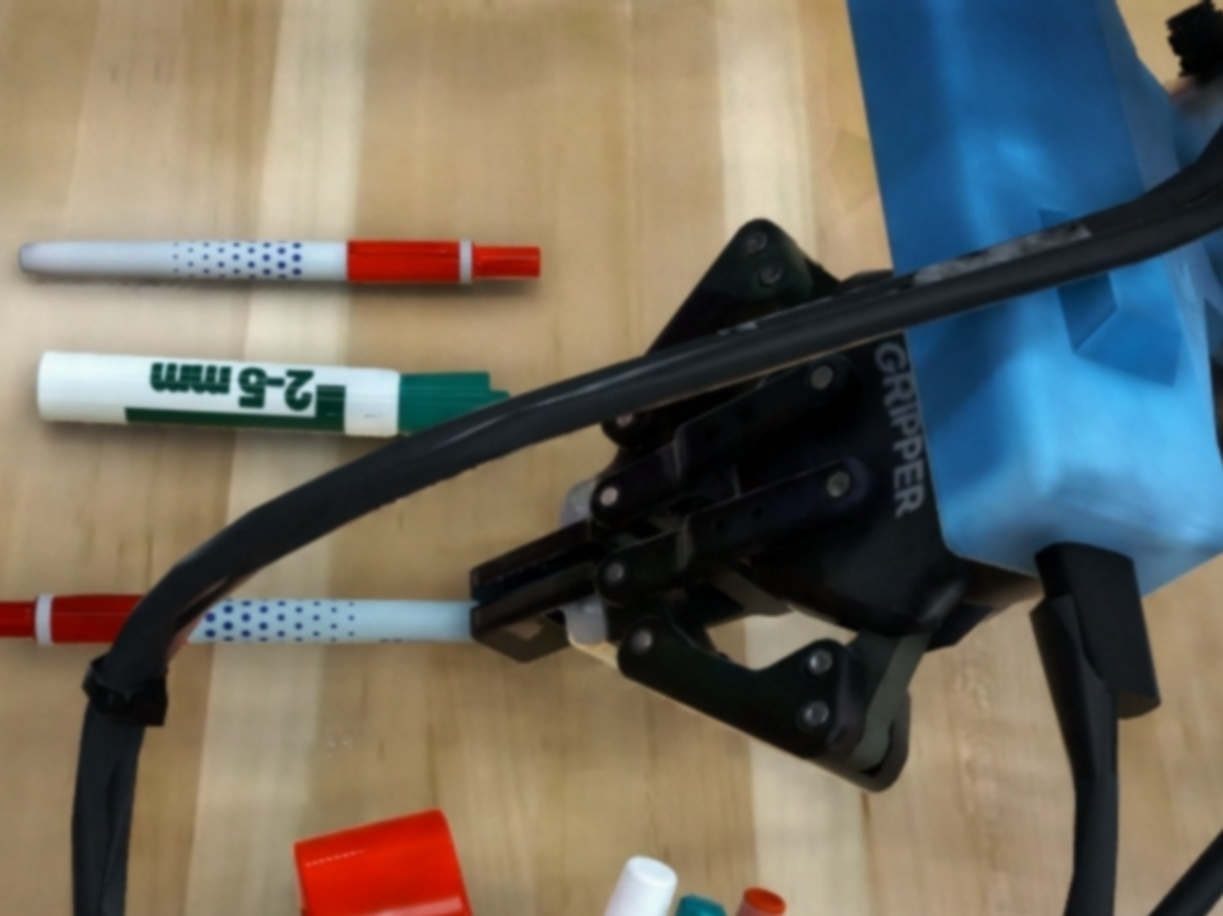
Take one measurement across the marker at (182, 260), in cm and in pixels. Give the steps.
Actual size ≈ 8.6 cm
Endpoints: (19, 260), (345, 260)
Apparent size = 345 − 19 = 326 px
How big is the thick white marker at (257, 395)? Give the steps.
Actual size ≈ 9.0 cm
Endpoints: (37, 385), (398, 403)
Apparent size = √((398 − 37)² + (403 − 385)²) = 361 px
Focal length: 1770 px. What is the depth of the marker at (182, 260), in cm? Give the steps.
Distance from the camera = focal length × actual size / apparent size = 1770 × 8.6 / 326 = 46.7 cm
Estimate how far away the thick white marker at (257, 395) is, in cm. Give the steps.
Distance from the camera = focal length × actual size / apparent size = 1770 × 9.0 / 361 = 44.1 cm
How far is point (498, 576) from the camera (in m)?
0.41
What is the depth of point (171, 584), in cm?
23.5
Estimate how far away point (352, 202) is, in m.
0.50
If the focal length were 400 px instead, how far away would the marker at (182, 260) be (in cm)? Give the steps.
Distance from the camera = focal length × actual size / apparent size = 400 × 8.6 / 326 = 10.6 cm
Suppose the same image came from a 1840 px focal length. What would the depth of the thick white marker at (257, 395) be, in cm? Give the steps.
Distance from the camera = focal length × actual size / apparent size = 1840 × 9.0 / 361 = 45.9 cm
